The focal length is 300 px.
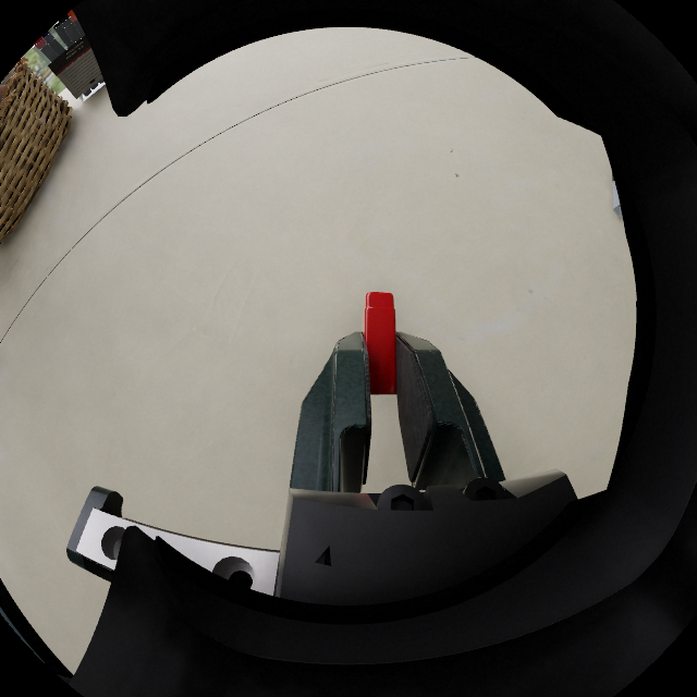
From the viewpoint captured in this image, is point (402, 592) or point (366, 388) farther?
point (366, 388)

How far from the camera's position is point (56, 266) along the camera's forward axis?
0.481 ft

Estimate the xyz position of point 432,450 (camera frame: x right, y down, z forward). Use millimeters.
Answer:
(19, 23, 63)

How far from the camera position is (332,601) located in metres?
0.020

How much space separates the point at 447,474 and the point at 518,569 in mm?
56

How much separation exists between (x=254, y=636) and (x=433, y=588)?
0.054 ft

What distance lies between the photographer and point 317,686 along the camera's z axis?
10mm

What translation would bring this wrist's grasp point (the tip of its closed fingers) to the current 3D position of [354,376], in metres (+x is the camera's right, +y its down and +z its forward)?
(-0.009, 0.010, -0.040)

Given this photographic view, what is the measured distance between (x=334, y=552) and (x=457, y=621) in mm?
15

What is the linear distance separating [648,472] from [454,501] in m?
0.021

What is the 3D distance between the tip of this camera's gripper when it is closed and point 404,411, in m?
0.033

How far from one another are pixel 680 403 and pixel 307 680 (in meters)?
0.029

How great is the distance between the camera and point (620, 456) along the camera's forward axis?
11 millimetres

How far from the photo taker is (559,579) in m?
0.011

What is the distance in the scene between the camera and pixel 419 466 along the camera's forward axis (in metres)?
0.068

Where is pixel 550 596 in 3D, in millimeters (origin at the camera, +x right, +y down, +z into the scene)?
(13, 15, 11)

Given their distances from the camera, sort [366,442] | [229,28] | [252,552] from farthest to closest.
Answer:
[366,442] > [252,552] > [229,28]

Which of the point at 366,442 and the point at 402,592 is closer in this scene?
the point at 402,592

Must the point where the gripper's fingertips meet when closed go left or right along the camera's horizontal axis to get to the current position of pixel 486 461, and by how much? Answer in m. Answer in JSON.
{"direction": "right", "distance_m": 0.019}

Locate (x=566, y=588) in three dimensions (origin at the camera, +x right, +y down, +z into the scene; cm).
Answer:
(1.4, 1.5, 1.1)

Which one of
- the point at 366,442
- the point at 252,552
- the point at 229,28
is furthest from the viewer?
the point at 366,442

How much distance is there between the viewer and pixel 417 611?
12 millimetres

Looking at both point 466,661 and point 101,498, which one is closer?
point 466,661

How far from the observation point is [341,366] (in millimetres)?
72

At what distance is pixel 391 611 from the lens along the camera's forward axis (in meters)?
0.012
